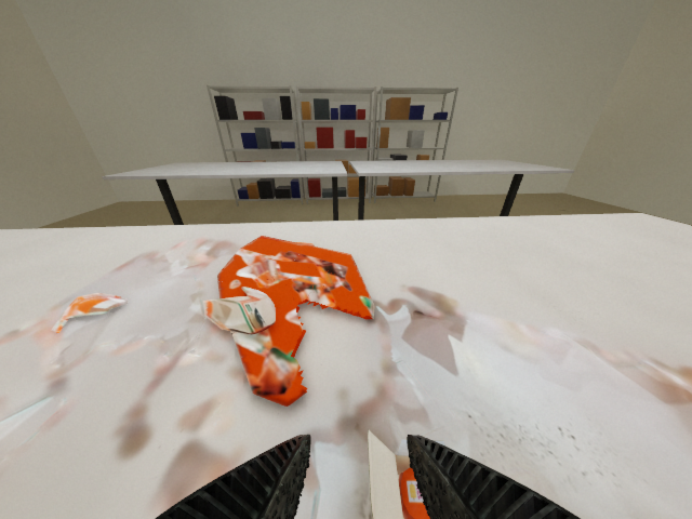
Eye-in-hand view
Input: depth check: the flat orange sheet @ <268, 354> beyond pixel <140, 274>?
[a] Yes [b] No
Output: b
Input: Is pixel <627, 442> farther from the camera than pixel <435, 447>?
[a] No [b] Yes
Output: b
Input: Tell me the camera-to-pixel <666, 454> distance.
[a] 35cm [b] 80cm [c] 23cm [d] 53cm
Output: c
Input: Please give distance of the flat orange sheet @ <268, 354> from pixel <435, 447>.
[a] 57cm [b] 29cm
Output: b
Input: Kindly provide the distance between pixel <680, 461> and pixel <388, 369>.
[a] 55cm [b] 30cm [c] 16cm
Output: b
